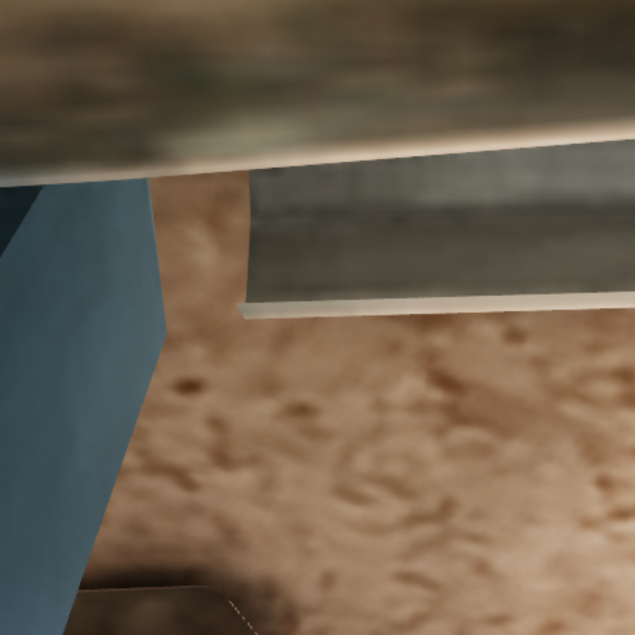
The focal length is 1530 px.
What is the direct line distance between the point at x=459, y=451 and the point at x=104, y=224? I need it in inches.
=> 3.1
Say the depth of the point at x=221, y=599. I need it in inches.
=> 6.4
Let me know whether the point at x=104, y=224 is farther from the camera than 5.9 inches.
=> no
For this image, determine the depth of the point at x=275, y=554. I need it in inches.
=> 6.5
